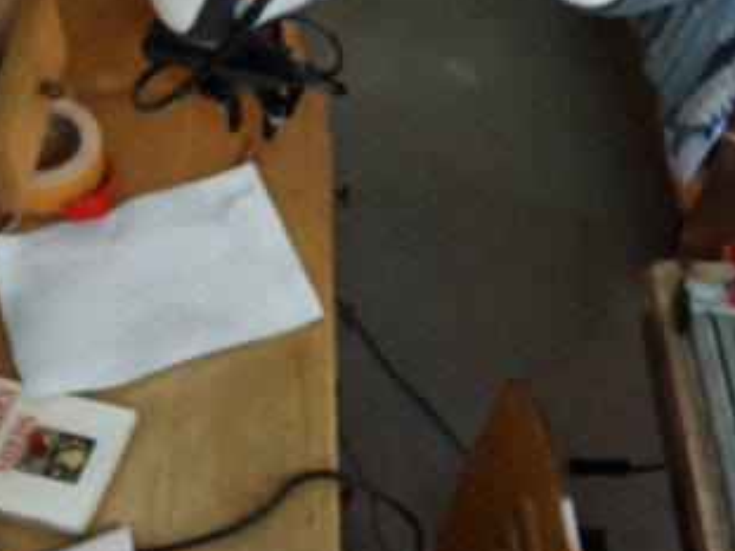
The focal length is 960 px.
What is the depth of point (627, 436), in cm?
168.0
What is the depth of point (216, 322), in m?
0.91
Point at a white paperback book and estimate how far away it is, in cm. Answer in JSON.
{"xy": [15, 469], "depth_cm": 77.8}
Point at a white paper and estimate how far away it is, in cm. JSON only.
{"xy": [239, 280], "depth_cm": 95.0}
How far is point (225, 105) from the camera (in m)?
1.02
